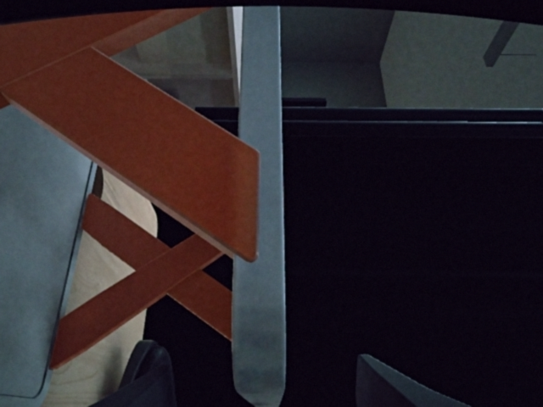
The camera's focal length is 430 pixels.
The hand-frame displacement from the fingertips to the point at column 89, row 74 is 2.2 inches to the left, 3.3 inches up and 1.4 inches forward.
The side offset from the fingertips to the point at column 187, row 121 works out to 0.9 inches to the left.
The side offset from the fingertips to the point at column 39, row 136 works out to 6.3 inches to the left.
